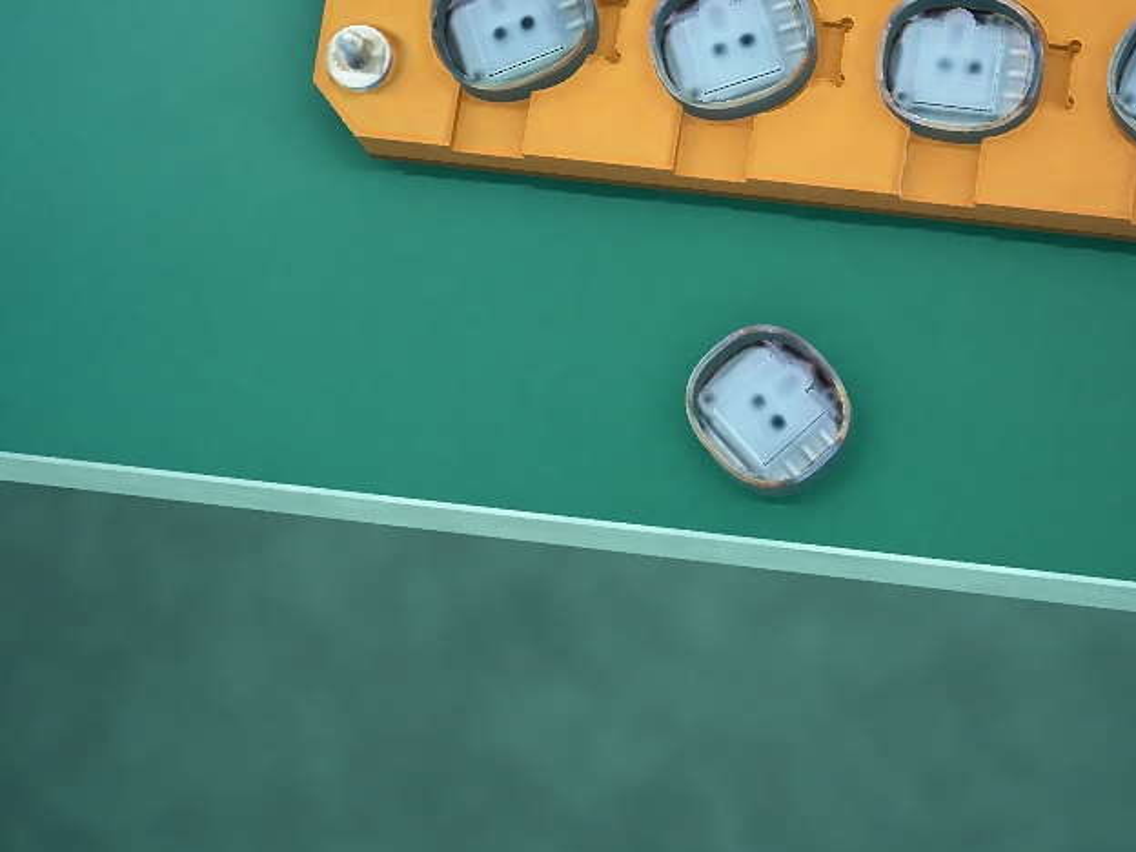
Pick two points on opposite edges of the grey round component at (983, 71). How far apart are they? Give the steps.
Actual size: about 2.9 cm
Edges: (876, 71), (1043, 71)
Size in pixels = 1043 - 876 = 167 px
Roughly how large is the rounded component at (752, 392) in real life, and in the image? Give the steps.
Actual size: about 3.0 cm
Edges: (710, 349), (829, 469)
Size in pixels = sqrt((829 - 710)^2 + (469 - 349)^2) = 169 px
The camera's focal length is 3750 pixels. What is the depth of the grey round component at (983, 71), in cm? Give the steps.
Distance = focal length * actual size / size in pixels = 3750 * 2.9 / 167 = 65.1 cm
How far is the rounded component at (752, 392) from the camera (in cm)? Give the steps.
Distance = focal length * actual size / size in pixels = 3750 * 3.0 / 169 = 66.6 cm
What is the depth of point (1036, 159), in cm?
64.7
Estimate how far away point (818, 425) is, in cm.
65.5
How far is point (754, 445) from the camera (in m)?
0.655
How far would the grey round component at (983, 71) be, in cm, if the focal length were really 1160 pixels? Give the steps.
Distance = focal length * actual size / size in pixels = 1160 * 2.9 / 167 = 20.1 cm
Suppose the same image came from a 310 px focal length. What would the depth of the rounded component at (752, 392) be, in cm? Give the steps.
Distance = focal length * actual size / size in pixels = 310 * 3.0 / 169 = 5.5 cm
